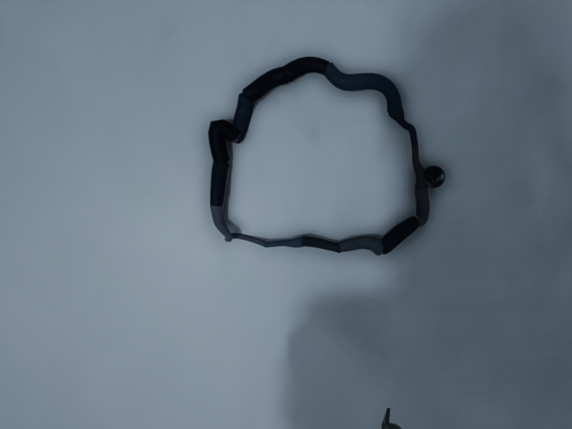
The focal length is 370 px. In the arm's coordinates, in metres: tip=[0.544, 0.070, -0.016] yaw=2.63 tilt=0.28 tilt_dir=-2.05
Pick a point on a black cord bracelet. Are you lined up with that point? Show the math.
Black cord bracelet: pixel (221, 127)
Going straight down, the gripper lands at: (303, 352)
Offset right in the image ≈ -0.024 m
Offset up in the image ≈ 0.085 m
Image right, in the arm's axes = (cos(yaw), sin(yaw)) = (cos(2.63), sin(2.63)) = (-0.872, 0.490)
Image up, in the arm's axes = (-sin(yaw), cos(yaw)) = (-0.490, -0.872)
Move = offset right · image right + offset up · image up = -0.024 · (-0.872, 0.490) + 0.085 · (-0.490, -0.872) = (-0.021, -0.086) m
Target = tip + move = (0.544, 0.070) + (-0.021, -0.086) = (0.523, -0.016) m
Length of the move = √((-0.021)² + (-0.086)²) = 0.089 m
Lined up (within 0.02 m)? 0.089 ≥ 0.02, so no
